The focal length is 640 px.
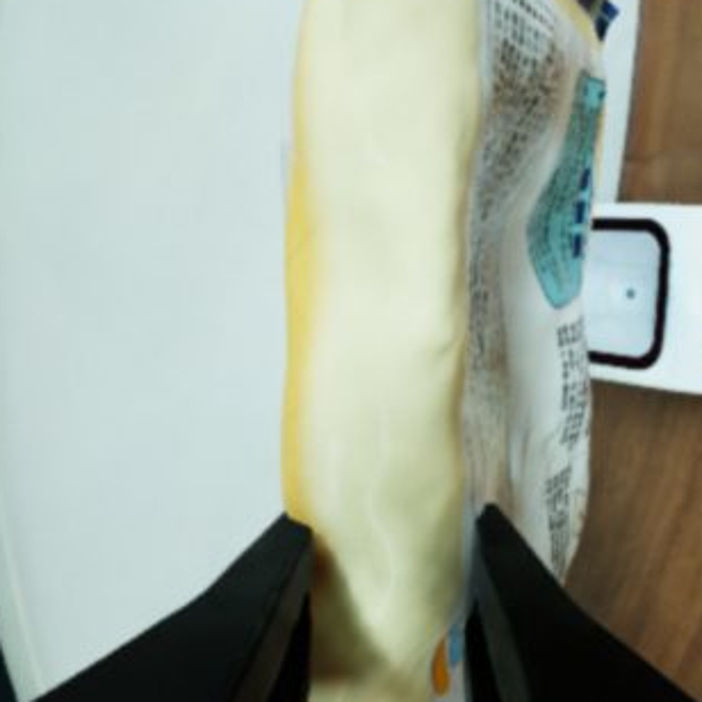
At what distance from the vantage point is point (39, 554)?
0.308m

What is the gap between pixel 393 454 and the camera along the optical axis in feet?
0.248

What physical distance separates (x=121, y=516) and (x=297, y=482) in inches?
10.72

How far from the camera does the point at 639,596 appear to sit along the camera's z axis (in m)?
0.356

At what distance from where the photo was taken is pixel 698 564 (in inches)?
12.36

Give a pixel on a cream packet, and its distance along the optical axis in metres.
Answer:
(388, 441), 0.075 metres

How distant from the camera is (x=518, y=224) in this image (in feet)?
0.409

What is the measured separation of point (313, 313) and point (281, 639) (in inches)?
1.52

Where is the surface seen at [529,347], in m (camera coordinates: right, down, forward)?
(0.038, -0.001, 0.130)

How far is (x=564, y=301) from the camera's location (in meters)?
0.139

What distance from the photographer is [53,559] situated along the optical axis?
31.1cm

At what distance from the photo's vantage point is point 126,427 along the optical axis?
30.6cm

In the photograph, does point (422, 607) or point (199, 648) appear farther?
point (422, 607)

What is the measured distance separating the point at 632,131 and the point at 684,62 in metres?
0.059

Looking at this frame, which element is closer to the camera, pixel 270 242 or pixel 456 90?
pixel 456 90

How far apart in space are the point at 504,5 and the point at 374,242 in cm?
3.6

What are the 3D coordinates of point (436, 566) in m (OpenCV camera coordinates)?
(0.011, 0.029, 0.083)

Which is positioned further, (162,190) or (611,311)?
(611,311)
